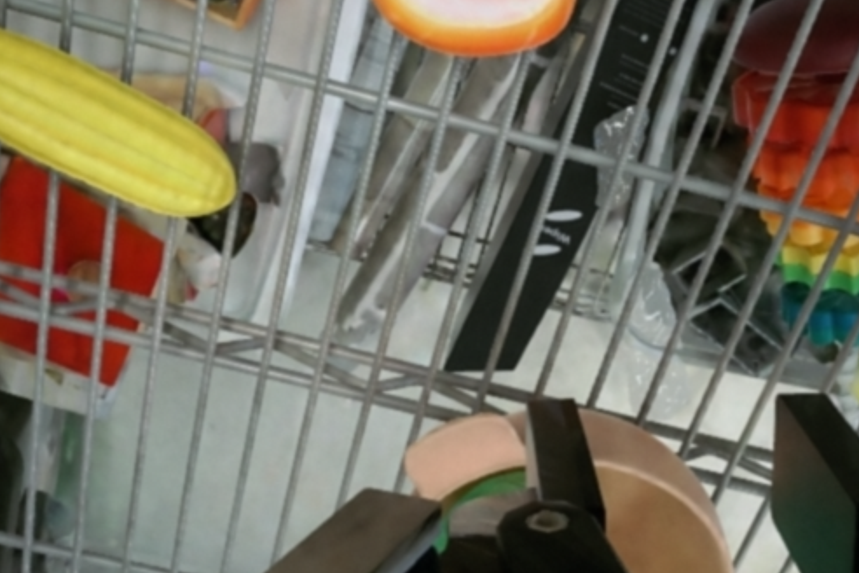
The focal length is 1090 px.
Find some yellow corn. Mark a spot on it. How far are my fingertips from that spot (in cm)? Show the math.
Where the fingertips would meet: pixel (671, 454), depth ≈ 17.0 cm
Yellow corn: pixel (75, 142), depth ≈ 32.2 cm
Forward = object depth - fingertip depth = 32.2 - 17.0 = 15.2 cm
Right of the fingertips ≈ -15.1 cm
Down from the fingertips ≈ -7.1 cm
Distance = sqrt(forward^2 + right^2 + down^2) = sqrt(15.2^2 + (-15.1)^2 + (-7.1)^2) = 22.6 cm
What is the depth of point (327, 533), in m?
0.114
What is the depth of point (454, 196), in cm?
94.4
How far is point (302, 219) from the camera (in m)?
0.825
